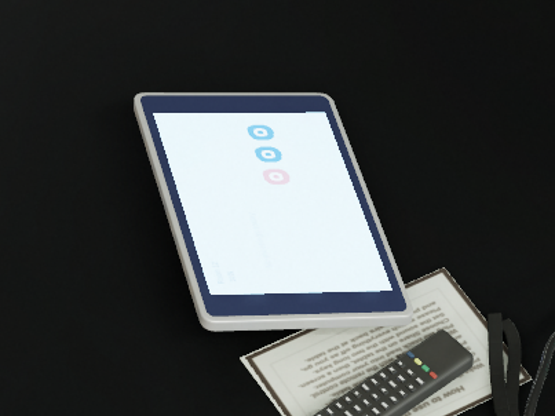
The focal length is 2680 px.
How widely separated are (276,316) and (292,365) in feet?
0.206

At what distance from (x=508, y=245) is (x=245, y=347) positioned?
0.247 metres

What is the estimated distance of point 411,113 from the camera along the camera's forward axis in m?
2.385

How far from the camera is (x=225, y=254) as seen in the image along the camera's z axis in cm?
218.4

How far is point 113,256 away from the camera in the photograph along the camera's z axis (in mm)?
2281

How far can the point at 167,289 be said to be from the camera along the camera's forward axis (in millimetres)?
2254

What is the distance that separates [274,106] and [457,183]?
173 mm

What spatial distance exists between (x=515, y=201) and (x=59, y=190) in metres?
0.396

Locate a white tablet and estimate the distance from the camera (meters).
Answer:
[225, 179], 2.249 meters

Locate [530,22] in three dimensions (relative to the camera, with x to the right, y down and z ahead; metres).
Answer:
(0.233, -0.170, 2.459)

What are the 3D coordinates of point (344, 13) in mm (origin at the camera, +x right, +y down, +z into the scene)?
(62, -180, 2475)

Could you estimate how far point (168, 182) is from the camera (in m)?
2.232

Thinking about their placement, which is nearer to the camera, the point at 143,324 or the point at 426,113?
the point at 143,324

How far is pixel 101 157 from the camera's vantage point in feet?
7.743

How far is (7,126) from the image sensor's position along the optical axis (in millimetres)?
2390

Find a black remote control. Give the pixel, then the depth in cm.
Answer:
(365, 402), 213.8 cm

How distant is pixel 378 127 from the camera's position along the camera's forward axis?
2374mm

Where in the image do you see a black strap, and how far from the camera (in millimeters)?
(510, 383), 2166 millimeters

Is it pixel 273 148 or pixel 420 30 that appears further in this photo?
pixel 420 30
